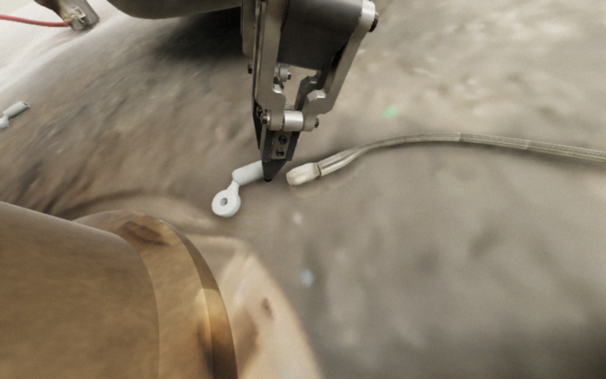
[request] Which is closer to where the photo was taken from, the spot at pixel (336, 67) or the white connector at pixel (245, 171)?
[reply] The spot at pixel (336, 67) is closest.
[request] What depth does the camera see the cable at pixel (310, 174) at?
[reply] 14.9 cm.
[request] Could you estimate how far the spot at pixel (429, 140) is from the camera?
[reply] Close to 15.0 cm.
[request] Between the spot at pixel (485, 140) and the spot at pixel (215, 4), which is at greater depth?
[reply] The spot at pixel (215, 4) is the farther one.
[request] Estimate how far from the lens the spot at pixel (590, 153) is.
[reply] Roughly 11.5 cm.
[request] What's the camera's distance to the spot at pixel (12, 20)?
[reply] Somewhere near 68.6 cm.
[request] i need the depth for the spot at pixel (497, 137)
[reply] Around 13.5 cm.
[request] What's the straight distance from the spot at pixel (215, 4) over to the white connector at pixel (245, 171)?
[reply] Roughly 21.7 cm in a straight line.
